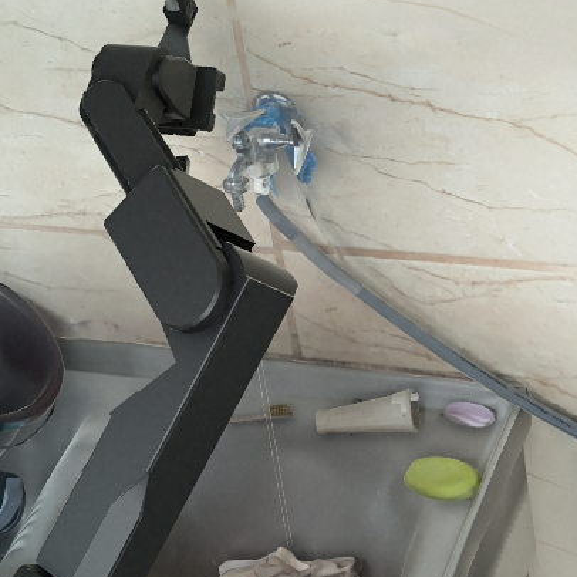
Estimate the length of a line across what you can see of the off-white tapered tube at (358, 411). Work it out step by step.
Actual size: about 12.6 cm
Edge pixels: (315, 412), (419, 411)
Size in pixels = sqrt((419 - 315)^2 + (412 - 411)^2) = 104 px
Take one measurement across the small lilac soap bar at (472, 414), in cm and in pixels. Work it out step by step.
Actual size: about 6.5 cm
Edge pixels: (444, 408), (493, 420)
Size in pixels = sqrt((493 - 444)^2 + (420 - 408)^2) = 50 px
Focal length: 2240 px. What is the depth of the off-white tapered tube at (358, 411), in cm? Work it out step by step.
Depth = focal length * actual size / size in pixels = 2240 * 12.6 / 104 = 271.4 cm
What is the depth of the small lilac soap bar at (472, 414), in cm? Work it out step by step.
Depth = focal length * actual size / size in pixels = 2240 * 6.5 / 50 = 291.2 cm
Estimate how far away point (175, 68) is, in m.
2.200
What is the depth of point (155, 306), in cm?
199.5
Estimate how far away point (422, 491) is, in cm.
260.6
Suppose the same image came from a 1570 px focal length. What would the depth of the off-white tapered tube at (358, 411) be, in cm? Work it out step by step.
Depth = focal length * actual size / size in pixels = 1570 * 12.6 / 104 = 190.2 cm
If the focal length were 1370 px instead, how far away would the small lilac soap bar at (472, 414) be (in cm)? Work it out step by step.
Depth = focal length * actual size / size in pixels = 1370 * 6.5 / 50 = 178.1 cm
